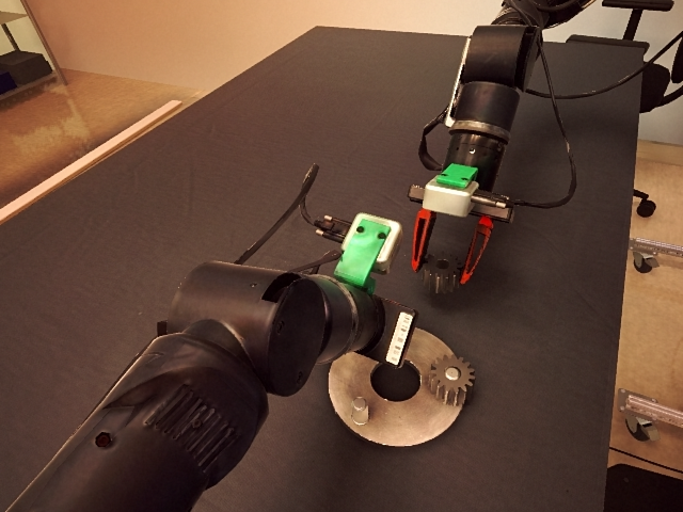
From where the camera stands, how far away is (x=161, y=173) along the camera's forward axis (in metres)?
0.796

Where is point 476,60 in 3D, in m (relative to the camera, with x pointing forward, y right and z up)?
(0.441, 0.135, 0.196)

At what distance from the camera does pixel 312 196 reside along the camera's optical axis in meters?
0.704

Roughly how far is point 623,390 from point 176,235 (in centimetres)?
128.3

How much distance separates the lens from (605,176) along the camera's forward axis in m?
0.681

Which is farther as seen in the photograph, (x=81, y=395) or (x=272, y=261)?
(x=272, y=261)

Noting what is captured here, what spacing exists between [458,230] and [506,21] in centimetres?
26.1

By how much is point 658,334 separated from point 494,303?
1350mm

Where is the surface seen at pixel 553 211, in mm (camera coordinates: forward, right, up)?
(629, 303, 63)

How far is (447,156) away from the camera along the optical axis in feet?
1.509

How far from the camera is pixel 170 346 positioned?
188 millimetres

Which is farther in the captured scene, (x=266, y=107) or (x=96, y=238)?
(x=266, y=107)

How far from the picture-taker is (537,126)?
810mm

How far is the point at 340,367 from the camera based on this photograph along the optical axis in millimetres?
461

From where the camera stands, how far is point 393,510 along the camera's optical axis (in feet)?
1.202

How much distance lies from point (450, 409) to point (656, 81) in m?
1.763

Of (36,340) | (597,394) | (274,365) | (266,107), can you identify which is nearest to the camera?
(274,365)
